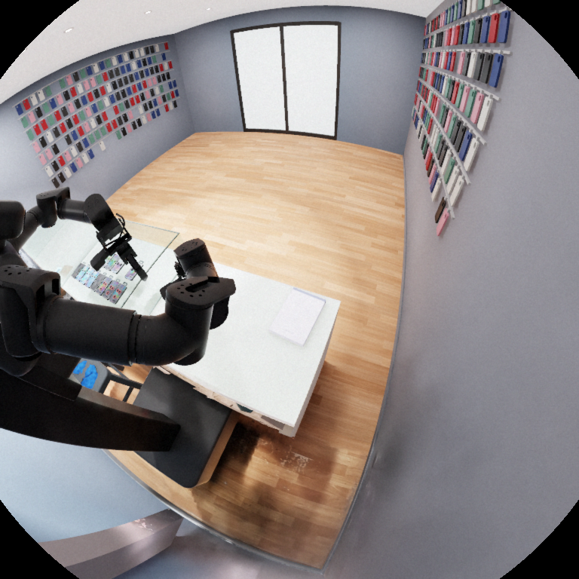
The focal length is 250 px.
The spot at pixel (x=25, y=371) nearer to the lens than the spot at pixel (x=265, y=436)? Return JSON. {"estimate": true}
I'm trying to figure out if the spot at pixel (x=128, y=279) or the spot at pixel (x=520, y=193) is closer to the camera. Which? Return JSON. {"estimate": "spot at pixel (x=520, y=193)"}
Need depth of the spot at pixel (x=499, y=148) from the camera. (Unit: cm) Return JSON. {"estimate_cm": 56.0}
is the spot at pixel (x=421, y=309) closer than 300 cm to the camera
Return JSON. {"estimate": true}
